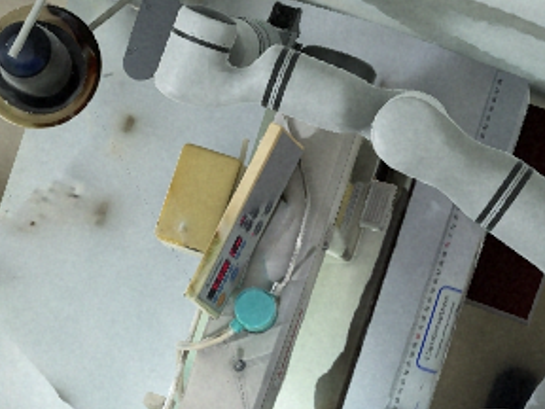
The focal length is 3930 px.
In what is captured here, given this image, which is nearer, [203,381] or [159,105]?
[203,381]

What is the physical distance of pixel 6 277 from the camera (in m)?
4.117

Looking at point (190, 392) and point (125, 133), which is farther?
point (125, 133)

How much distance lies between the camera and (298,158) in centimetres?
386.9

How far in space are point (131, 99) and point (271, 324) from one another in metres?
0.381

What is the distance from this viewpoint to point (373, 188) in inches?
158.16

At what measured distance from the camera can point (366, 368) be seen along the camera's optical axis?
13.357ft

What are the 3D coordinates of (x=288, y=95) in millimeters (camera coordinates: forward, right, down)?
(3572, 15, -99)

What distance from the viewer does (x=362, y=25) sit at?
4.115 metres

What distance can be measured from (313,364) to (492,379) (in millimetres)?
822

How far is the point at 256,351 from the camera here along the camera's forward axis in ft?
12.680

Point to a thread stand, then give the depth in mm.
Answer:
[93, 74], 3959 mm

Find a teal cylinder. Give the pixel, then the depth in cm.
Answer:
(256, 317), 383.4 cm

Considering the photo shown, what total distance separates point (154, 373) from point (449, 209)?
0.352 m

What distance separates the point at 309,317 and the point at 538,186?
57.2 cm

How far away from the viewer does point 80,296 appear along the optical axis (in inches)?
161.71

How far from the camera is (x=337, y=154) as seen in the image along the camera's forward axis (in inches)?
152.87

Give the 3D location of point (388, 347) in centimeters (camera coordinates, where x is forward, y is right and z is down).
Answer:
(407.2, 12.1, 14.8)
